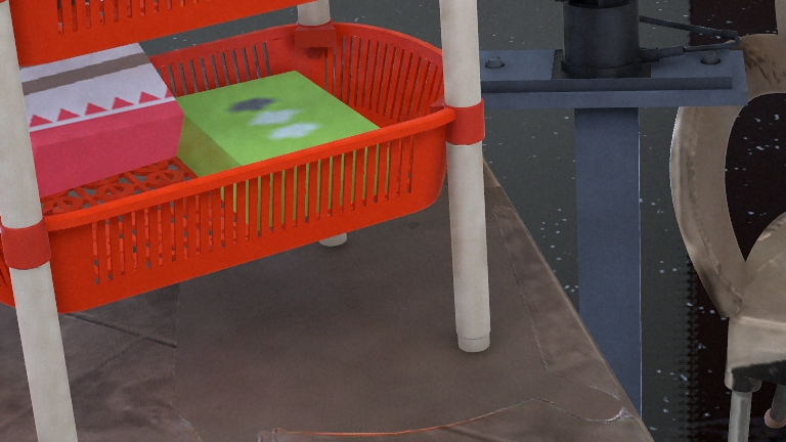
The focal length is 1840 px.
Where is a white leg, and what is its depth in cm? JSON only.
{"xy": [36, 282], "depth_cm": 95.2}
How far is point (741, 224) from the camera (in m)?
2.763
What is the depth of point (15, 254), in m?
0.943
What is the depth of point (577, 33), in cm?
147.7
